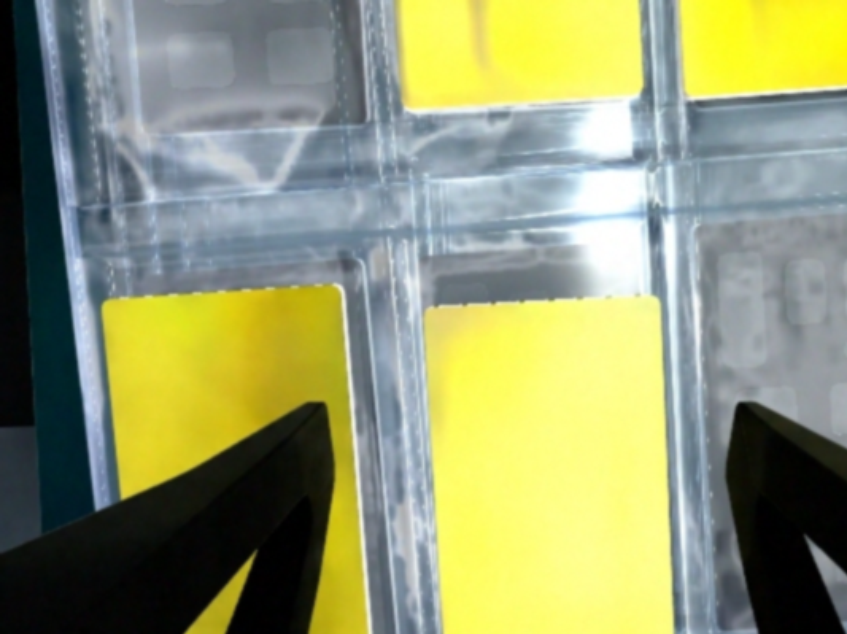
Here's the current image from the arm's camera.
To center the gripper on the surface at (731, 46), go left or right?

right

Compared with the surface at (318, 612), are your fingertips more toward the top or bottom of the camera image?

top

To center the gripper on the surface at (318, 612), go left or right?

left

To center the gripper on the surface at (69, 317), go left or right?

left

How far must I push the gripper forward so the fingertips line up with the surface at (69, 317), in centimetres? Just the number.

10.8

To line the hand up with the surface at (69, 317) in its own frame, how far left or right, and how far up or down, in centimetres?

13.2 left and 3.9 down

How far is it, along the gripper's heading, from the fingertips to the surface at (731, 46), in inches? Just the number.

3.4

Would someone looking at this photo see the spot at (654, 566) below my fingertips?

yes

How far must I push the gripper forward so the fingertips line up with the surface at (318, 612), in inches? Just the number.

1.2

